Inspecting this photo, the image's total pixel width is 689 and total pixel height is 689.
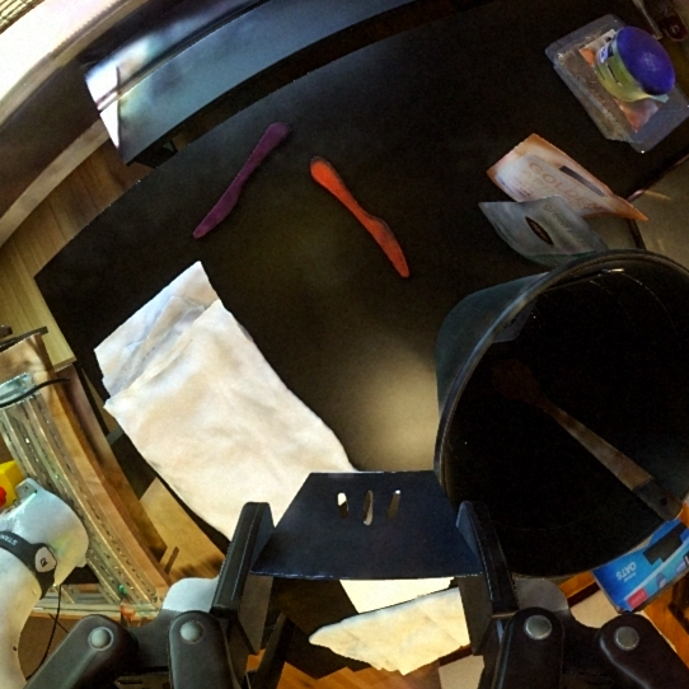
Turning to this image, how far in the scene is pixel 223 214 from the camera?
18.35 inches

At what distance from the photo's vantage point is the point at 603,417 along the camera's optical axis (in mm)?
397

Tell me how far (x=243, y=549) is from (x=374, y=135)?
0.475 meters

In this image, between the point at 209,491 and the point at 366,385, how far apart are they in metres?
0.278

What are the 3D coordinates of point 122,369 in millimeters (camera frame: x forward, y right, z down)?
(510, -307, 34)

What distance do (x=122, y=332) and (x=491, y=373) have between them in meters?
0.493

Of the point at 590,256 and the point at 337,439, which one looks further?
the point at 337,439

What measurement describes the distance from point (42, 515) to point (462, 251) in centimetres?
73.3

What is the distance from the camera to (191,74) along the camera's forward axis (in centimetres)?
69.0

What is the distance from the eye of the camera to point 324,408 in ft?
1.741

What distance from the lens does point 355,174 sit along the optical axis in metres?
0.461

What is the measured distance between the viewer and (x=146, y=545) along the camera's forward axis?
62.7 centimetres

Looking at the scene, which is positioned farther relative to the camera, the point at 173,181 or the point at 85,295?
the point at 85,295

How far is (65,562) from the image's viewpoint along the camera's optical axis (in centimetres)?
48.7

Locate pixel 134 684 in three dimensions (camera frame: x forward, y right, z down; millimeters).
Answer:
(55, -44, 68)

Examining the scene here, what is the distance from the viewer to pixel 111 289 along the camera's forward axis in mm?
492

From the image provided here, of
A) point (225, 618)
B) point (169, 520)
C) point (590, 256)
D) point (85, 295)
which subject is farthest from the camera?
point (169, 520)
